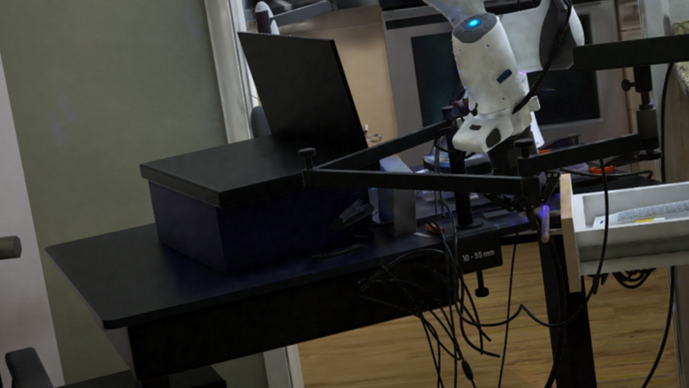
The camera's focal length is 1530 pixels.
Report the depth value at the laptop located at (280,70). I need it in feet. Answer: 8.9
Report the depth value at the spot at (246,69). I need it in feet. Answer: 11.5
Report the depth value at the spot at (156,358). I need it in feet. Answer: 8.1
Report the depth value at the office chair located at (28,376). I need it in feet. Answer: 7.6
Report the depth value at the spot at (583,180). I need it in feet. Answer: 9.0
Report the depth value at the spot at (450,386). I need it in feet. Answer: 13.0
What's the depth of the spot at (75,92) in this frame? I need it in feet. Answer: 11.5
